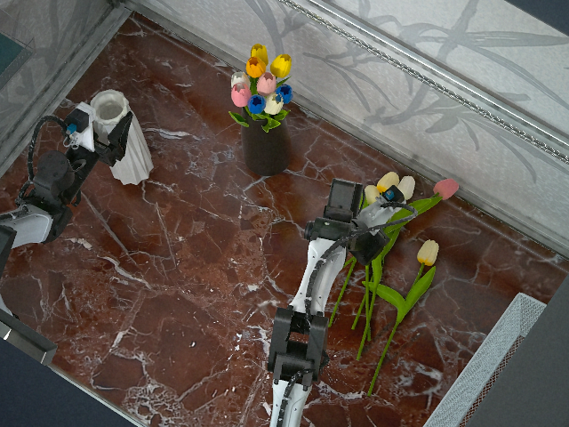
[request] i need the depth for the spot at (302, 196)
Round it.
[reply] 4.1 m
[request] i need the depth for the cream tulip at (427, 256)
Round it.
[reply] 4.0 m
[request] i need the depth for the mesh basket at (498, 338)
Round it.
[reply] 3.6 m
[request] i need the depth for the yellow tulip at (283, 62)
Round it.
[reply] 3.9 m
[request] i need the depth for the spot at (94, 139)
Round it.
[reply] 3.9 m
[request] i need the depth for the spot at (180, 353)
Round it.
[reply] 4.0 m
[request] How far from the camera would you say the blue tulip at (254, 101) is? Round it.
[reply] 3.9 m
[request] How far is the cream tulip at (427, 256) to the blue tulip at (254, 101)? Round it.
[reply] 0.4 m
